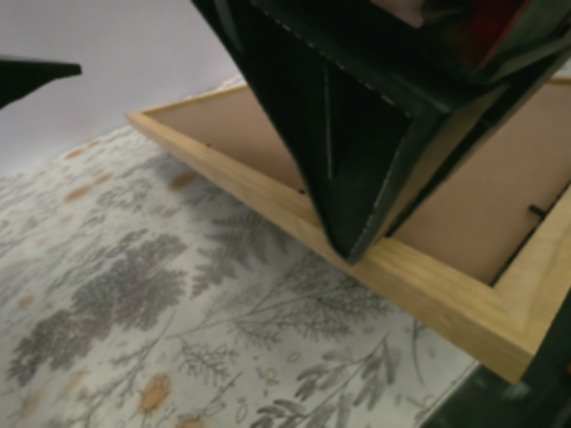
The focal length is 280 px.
For the point at (69,400) and the point at (202,69), whose distance to the camera is larger?
Answer: point at (202,69)
What's the camera's distance to the point at (72,83)? [cm] Number only.
Answer: 54.5
Compared with the point at (521,185), is the point at (307,351) closer to the camera? Reply YES or NO.
Answer: NO
Could you estimate how far the point at (439,198) is from the camera? [cm] Number only.
Answer: 13.8
Compute the depth of the point at (219,176) in camera coordinates. [cm] Number only.
Answer: 19.0
